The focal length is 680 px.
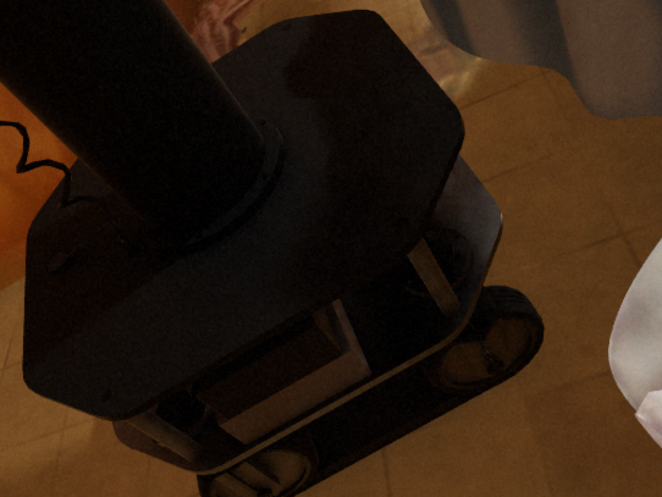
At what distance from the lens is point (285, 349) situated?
61.8 cm

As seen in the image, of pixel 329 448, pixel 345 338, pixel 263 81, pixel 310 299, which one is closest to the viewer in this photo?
pixel 310 299

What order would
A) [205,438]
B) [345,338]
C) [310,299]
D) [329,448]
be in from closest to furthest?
[310,299]
[345,338]
[205,438]
[329,448]

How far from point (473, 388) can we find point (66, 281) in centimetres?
51.1

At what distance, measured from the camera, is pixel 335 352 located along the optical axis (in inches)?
25.24

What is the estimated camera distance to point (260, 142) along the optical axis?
71.7 centimetres

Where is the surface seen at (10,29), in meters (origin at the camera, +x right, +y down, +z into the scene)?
(-0.240, -0.163, 0.523)

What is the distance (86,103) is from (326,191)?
22.5 centimetres

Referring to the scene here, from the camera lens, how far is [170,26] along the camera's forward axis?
60.4 centimetres

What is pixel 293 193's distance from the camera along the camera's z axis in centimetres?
67.8

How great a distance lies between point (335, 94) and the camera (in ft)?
2.452

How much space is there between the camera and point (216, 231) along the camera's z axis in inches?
26.65

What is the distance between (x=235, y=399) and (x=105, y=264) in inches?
8.89

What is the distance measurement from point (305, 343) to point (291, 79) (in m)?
0.338

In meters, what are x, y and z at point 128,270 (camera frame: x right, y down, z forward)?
(-0.213, 0.024, 0.724)

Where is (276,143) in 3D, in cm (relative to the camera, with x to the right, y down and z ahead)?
(-5.7, -10.9, 72.1)

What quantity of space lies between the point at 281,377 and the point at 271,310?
8.3 cm

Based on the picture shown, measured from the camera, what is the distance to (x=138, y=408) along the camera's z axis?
0.600 meters

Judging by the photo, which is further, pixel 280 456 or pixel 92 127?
pixel 280 456

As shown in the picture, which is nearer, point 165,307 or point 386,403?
point 165,307

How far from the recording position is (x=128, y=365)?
2.083 feet

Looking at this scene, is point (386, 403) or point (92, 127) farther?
point (386, 403)

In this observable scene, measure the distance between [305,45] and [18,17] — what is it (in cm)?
38.3
